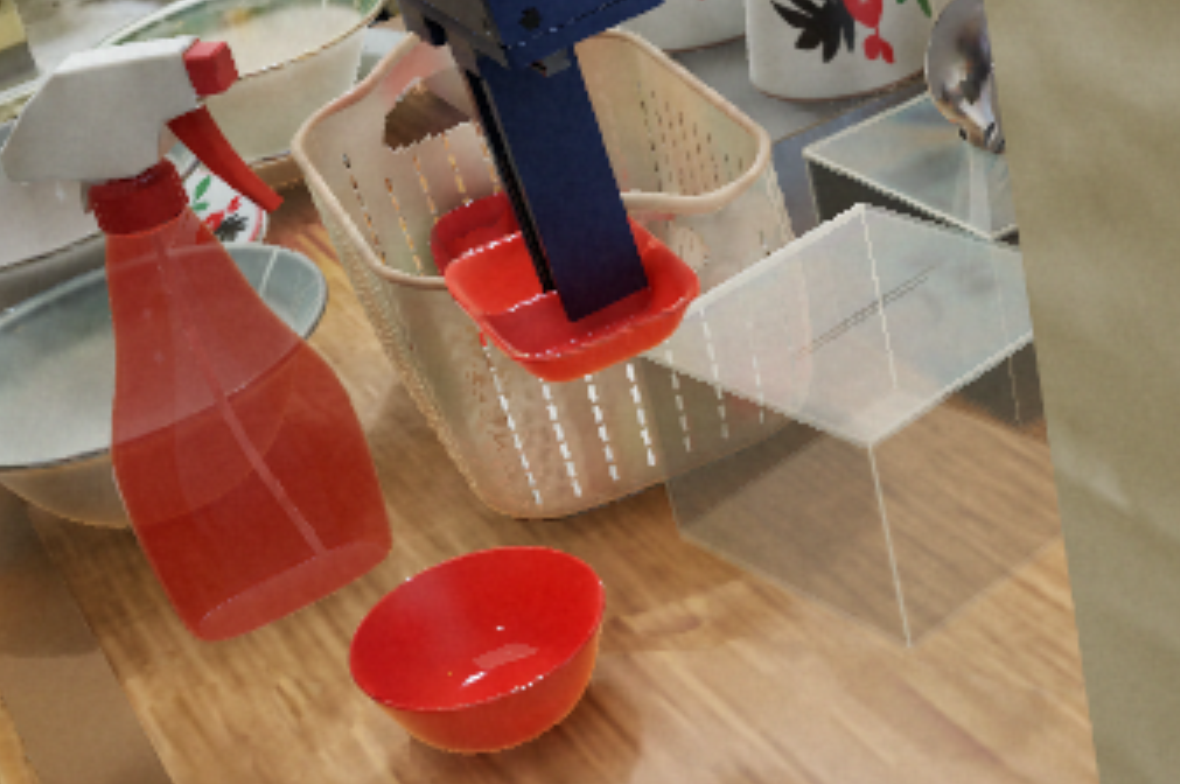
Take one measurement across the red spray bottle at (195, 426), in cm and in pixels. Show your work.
Real size ≈ 8.5 cm
Edge pixels: (112, 460), (335, 371)
Size in pixels = √((335 − 112)² + (460 − 371)²) = 240 px
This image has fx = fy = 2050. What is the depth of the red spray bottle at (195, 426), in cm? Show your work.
Depth = focal length × real size ÷ size in pixels = 2050 × 8.5 ÷ 240 = 72.6 cm
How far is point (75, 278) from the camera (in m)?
0.905
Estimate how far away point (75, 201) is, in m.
1.025
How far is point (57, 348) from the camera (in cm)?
89.3
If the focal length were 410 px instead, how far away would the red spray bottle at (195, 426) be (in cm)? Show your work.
Depth = focal length × real size ÷ size in pixels = 410 × 8.5 ÷ 240 = 14.5 cm
